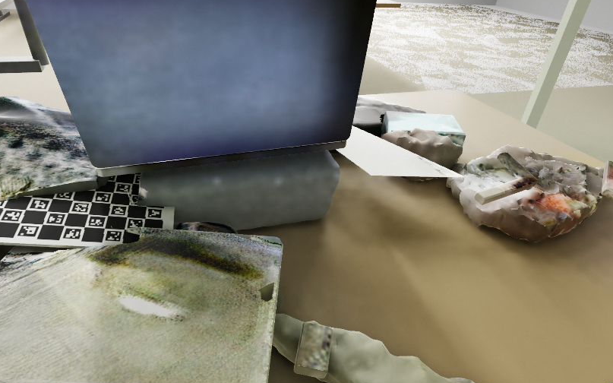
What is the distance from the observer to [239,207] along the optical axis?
0.54m

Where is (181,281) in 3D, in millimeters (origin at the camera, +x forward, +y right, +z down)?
(388, -129, 93)

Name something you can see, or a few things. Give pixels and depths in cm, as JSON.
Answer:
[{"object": "paper", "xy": [360, 146], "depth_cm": 65.8}, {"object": "small rectangular block", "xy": [312, 342], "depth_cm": 35.7}, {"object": "flat rectangular box", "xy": [140, 346], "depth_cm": 32.7}, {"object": "laptop", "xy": [288, 54], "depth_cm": 44.5}]

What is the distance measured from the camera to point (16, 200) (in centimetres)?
44.0

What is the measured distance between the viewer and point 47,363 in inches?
12.15

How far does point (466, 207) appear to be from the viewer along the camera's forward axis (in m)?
0.64

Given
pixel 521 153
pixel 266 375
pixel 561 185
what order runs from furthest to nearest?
1. pixel 521 153
2. pixel 561 185
3. pixel 266 375

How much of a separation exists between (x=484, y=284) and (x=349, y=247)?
19.3 cm

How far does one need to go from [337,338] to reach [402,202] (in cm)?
34.5

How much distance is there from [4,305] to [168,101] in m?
0.26

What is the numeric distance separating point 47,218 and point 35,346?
0.548 feet

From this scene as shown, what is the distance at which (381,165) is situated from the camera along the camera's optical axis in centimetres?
60.9

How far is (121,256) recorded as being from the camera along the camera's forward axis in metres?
0.41

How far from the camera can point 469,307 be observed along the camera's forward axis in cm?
48.1

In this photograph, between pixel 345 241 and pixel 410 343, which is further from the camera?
pixel 345 241

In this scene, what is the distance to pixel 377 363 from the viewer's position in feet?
1.21

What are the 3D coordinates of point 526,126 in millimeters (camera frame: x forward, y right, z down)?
(1023, 600, -177)

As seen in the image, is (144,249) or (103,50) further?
(144,249)
